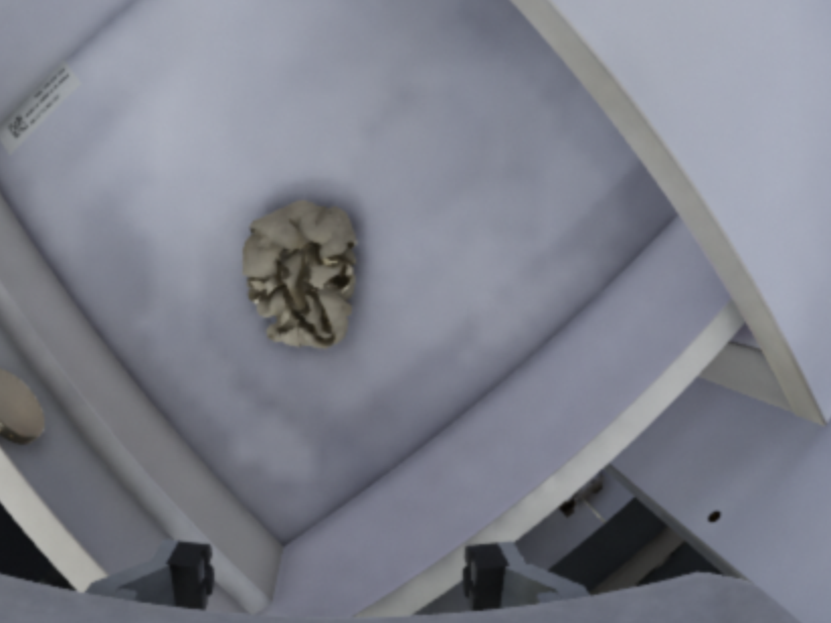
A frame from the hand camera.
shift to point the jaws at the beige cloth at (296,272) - Left 1.0 inches, then up 3.2 inches
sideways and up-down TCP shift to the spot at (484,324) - Right 3.6 inches, then up 1.8 inches
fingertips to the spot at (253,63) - 11.9 inches
